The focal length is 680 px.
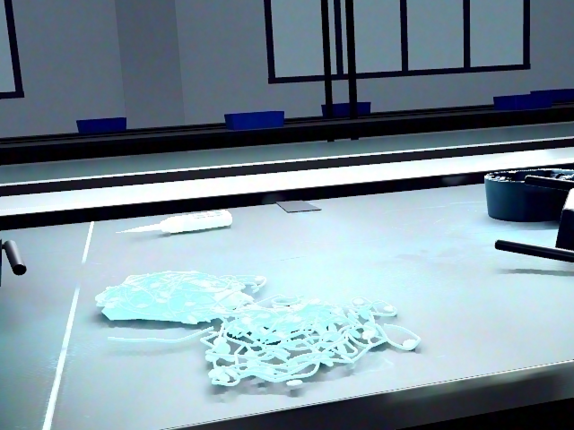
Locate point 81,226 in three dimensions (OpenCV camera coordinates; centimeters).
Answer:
(-34.3, 1.9, 113.0)

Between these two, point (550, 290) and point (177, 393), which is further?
point (550, 290)

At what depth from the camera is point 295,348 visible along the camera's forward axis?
51.8cm

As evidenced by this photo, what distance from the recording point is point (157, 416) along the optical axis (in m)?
0.436

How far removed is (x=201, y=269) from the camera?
0.801 meters

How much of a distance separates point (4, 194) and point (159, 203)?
577 millimetres

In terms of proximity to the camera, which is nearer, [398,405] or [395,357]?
[398,405]

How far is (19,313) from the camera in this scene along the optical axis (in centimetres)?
66.9

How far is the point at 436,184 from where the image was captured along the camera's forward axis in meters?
1.311

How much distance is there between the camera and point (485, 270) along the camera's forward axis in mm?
723

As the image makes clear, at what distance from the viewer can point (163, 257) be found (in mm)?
871

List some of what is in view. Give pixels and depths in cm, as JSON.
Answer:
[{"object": "white glue bottle", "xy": [205, 218], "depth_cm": 102.8}, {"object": "grey plate", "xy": [292, 204], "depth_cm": 120.0}]

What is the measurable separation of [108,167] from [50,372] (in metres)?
1.687

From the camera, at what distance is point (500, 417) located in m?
1.913

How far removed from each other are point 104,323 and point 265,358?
7.61 inches

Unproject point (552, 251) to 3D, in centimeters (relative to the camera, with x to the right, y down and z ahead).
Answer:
(27.8, 3.8, 70.7)

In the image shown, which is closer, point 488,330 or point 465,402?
point 465,402

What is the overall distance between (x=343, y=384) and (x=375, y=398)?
26mm
